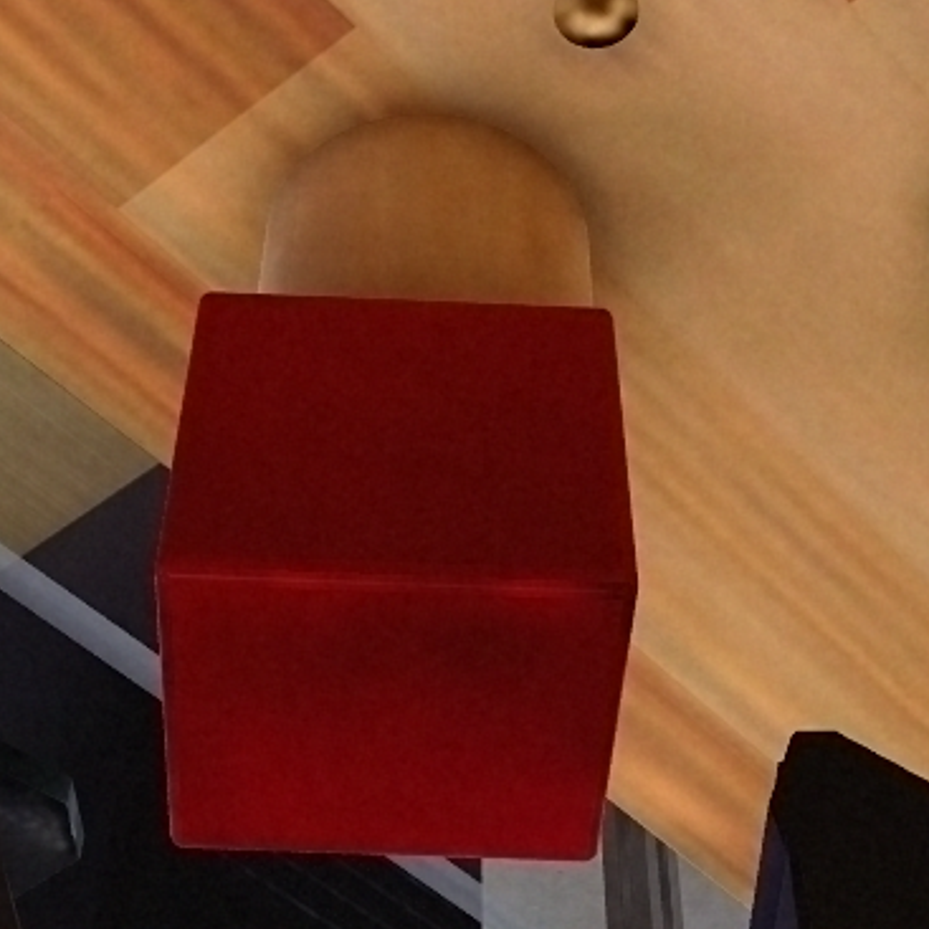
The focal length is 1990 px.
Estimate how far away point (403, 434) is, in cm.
13.4
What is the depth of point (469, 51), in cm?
16.7
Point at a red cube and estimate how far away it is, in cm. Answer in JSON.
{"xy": [474, 560], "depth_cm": 12.5}
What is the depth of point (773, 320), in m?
0.186
